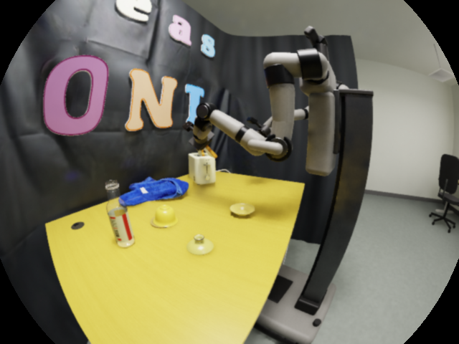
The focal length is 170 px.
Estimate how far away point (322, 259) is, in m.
0.564
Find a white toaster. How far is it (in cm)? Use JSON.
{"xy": [199, 166], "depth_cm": 93.2}
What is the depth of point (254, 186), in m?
0.955
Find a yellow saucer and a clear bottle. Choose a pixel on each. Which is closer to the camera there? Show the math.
Yellow saucer: pixel (241, 211), depth ≈ 64.1 cm
Clear bottle: pixel (128, 239), depth ≈ 38.8 cm
Compare the depths: 38.8 < 64.1
Closer: clear bottle
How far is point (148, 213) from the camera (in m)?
0.606
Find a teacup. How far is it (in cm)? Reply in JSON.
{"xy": [161, 218], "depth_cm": 51.4}
